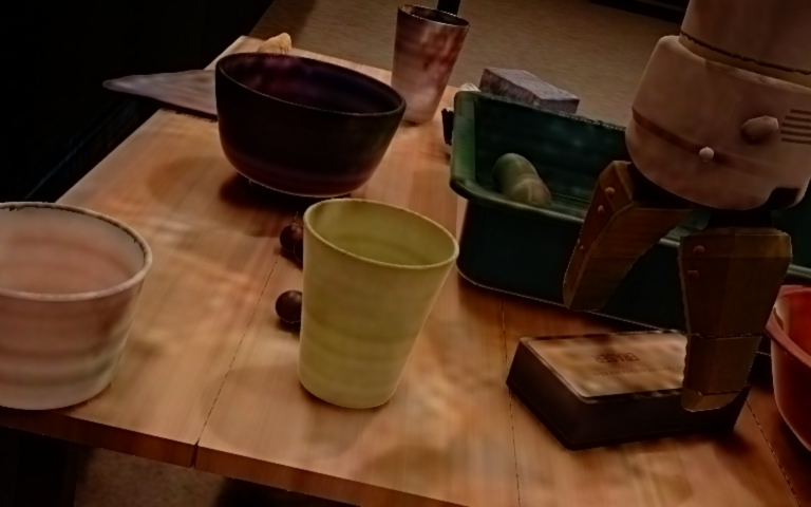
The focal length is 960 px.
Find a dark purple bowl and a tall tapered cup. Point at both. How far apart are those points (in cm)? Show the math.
Dark purple bowl: pixel (288, 153), depth ≈ 65.3 cm
Tall tapered cup: pixel (433, 32), depth ≈ 92.7 cm
Offset across the image ≈ 18.0 cm
Depth offset = 92.7 - 65.3 = 27.4 cm
Total distance = √(offset across the image² + depth offset²) = √(18.0² + 27.4²) = 32.8 cm
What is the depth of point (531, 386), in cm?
51.4
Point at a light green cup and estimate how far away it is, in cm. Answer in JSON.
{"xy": [350, 274], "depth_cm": 43.8}
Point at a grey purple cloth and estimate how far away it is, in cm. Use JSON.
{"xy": [177, 89], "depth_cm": 86.2}
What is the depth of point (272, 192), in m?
0.699
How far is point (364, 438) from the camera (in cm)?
46.0
